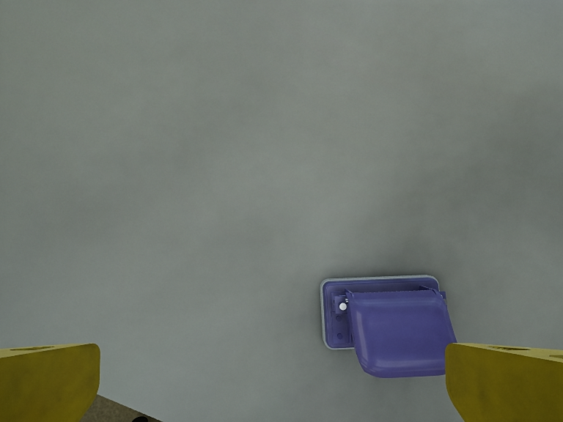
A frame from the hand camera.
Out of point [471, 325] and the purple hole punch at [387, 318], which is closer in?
The purple hole punch at [387, 318].
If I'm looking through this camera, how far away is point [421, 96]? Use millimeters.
235 mm.
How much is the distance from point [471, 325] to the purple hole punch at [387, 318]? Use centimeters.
11 cm.
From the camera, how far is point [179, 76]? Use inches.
9 in.
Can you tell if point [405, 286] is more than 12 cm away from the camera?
Yes.
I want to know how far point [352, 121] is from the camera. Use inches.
9 in.
